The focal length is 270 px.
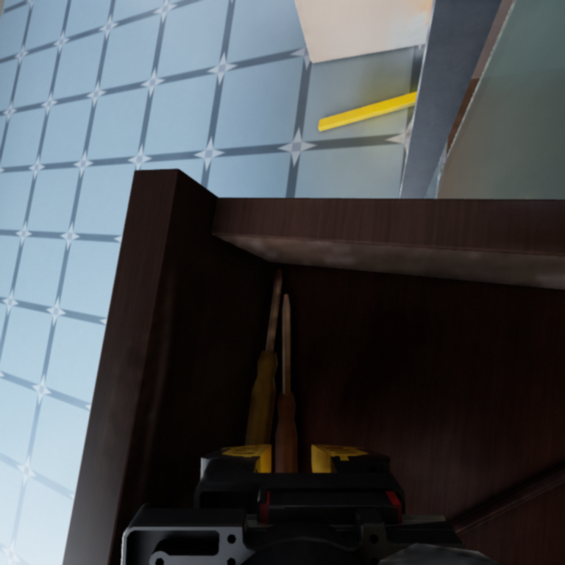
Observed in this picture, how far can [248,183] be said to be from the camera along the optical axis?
1.277 meters

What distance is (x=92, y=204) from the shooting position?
1.626 metres

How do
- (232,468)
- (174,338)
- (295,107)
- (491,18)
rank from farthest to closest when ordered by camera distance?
(295,107) → (491,18) → (174,338) → (232,468)

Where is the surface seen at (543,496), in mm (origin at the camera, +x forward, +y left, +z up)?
(149, -143, -117)

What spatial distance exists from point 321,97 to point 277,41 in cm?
40.8

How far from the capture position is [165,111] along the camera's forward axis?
150.6cm

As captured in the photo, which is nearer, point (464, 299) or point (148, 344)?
point (148, 344)

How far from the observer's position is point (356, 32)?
1057 mm

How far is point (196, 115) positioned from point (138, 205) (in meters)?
1.599

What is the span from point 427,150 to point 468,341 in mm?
298

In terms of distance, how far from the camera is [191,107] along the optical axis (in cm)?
144.6

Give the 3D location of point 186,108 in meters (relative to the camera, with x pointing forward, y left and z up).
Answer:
(1.457, 0.515, 0.933)

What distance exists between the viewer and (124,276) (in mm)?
121

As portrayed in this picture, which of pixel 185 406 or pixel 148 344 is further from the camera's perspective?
pixel 185 406

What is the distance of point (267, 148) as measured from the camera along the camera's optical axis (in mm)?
1263

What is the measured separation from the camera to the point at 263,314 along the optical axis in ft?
0.707

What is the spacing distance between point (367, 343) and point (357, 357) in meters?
0.013
